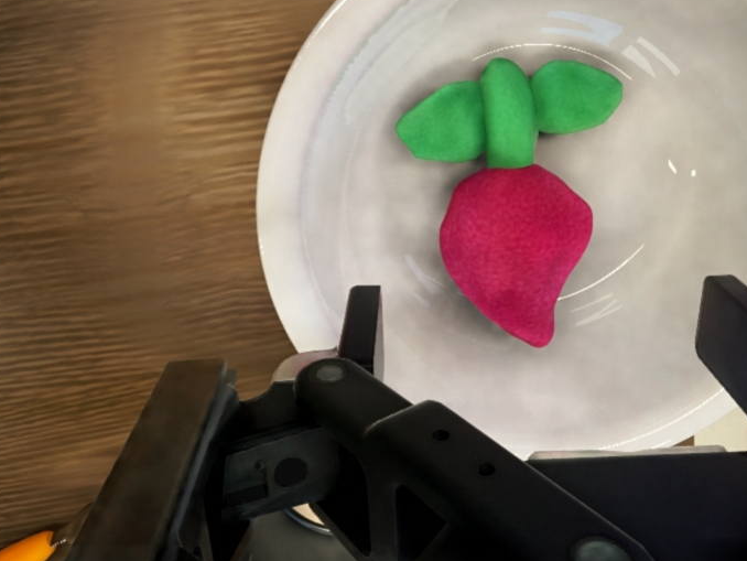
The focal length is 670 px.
Up or down from the gripper's aim in the wrist cam: how far to the spot at column 540, row 109, in mm? The TCP, moving up or down in the tool frame to center on the spot at column 540, row 109, needs to go 29 millimetres up.
Robot, how far forward along the tool axis is the spot at column 209, row 174 from your fingertips, in mm? In the pointing direction, the distance still to close between the jaws and the spot at column 209, row 174 is 128 millimetres.
Should the hand be moved left or right to match up with the spot at column 209, row 174? In this image, the spot at column 209, row 174 sits on the gripper's left.
Q: in the end effector's frame, how should the end effector translate to align with the spot at column 49, row 356, in mm? To point right at the spot at column 49, row 356, I need to shift 199 millimetres left and 84 millimetres down.
fingertips to the spot at column 540, row 109, forward component along the gripper's axis only, in mm? In the gripper's forward direction, the gap from the tips to the spot at column 540, row 109 measures 114 millimetres.
